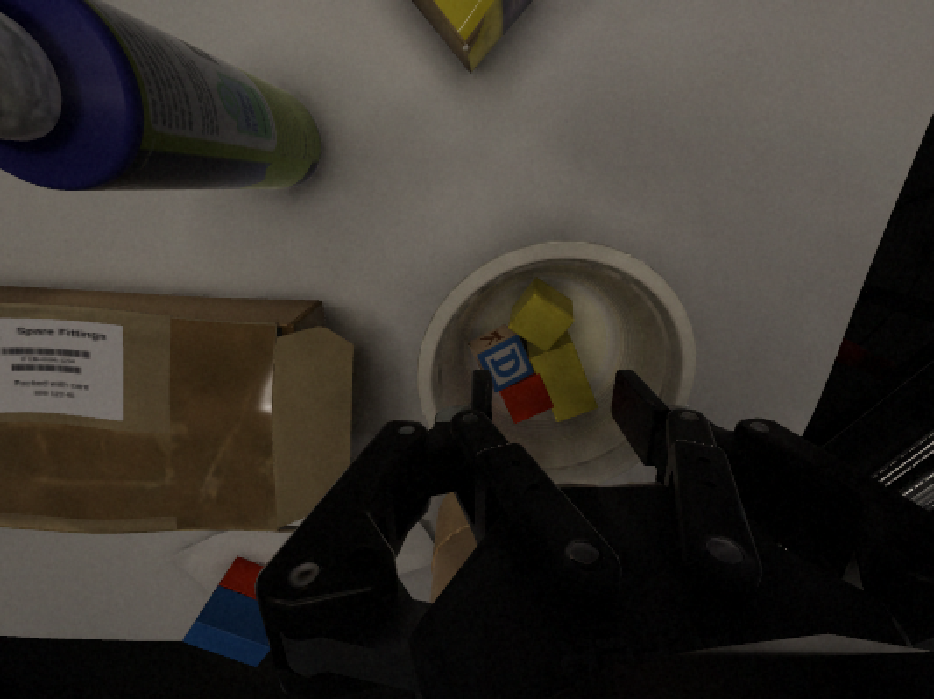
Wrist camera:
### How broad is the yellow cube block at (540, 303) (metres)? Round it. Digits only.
0.03

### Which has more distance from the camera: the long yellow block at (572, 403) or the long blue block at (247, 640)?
long blue block

